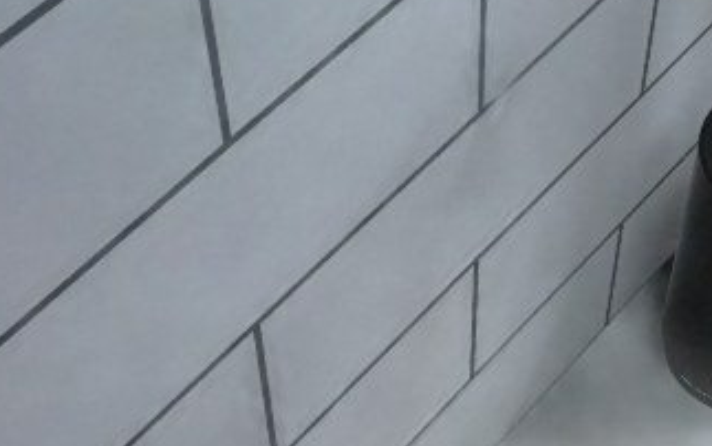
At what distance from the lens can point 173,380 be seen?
21.4 centimetres

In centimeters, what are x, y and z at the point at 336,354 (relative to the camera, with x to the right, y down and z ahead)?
(-0.3, 2.0, 25.1)

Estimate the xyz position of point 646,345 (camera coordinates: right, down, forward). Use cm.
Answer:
(6.3, 2.6, 35.2)

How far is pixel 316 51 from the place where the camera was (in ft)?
0.657

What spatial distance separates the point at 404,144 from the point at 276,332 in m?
0.032

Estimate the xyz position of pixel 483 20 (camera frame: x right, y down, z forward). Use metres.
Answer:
(0.018, -0.028, 0.232)

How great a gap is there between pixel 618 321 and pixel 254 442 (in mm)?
134

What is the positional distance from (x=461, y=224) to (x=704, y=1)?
0.233 feet

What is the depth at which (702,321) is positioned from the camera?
1.057ft

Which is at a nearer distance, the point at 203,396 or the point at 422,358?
the point at 203,396

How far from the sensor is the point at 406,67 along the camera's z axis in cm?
22.1

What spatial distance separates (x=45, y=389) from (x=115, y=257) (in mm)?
18

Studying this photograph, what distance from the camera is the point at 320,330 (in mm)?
242

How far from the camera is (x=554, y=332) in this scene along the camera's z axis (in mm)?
330

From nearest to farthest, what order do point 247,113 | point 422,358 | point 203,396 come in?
point 247,113
point 203,396
point 422,358

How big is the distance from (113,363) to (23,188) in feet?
0.124

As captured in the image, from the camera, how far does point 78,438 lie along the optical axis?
203mm

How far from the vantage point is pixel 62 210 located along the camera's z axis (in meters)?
0.176

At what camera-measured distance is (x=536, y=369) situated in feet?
1.094

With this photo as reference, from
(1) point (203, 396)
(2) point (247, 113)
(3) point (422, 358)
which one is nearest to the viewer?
(2) point (247, 113)

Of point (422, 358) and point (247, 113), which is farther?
point (422, 358)
